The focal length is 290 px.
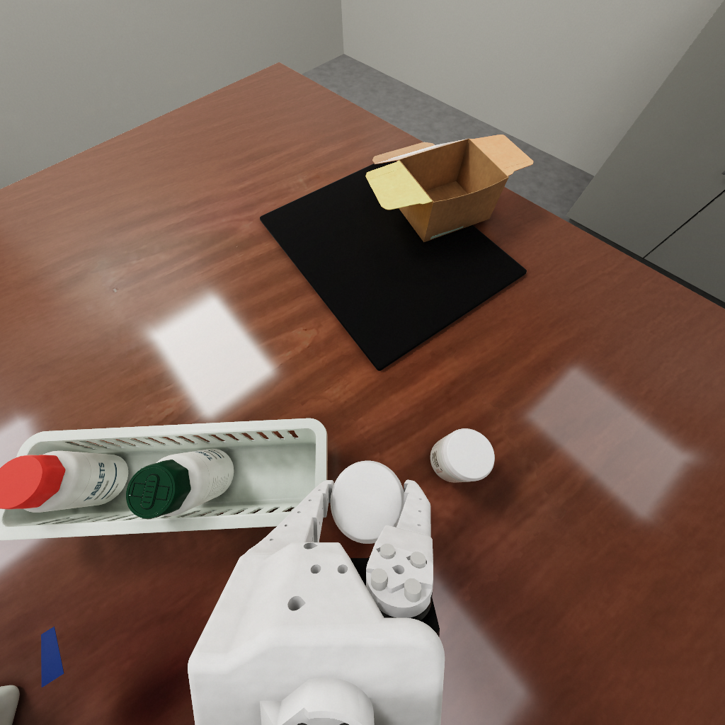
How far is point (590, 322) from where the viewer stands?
1.128ft

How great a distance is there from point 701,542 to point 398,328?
337 millimetres

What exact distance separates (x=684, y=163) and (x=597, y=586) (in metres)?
1.577

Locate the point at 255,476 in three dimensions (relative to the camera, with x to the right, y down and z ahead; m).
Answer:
(-0.104, 0.111, 0.277)

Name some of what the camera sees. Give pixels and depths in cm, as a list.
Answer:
- red capped pill bottle (91, 471): 23.9 cm
- cardboard box (481, 174): 38.8 cm
- green capped pill bottle (219, 472): 24.7 cm
- black mat (357, 259): 38.0 cm
- white capped pill bottle (454, 454): 23.0 cm

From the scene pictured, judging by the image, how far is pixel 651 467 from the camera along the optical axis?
0.278 m

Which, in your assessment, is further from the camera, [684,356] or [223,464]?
[684,356]

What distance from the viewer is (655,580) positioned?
0.243 metres

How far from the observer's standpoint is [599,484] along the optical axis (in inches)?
10.74

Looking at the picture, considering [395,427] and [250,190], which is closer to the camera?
[395,427]

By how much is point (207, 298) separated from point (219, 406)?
14.8 cm

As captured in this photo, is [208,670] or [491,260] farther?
[491,260]

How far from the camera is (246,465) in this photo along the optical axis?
0.281 meters

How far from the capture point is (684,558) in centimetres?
24.8

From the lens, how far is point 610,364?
1.056 feet

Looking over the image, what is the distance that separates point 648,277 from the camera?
37.0cm

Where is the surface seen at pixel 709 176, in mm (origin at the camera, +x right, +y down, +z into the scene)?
(1252, -672, 1033)

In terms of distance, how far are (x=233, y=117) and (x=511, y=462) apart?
717 millimetres
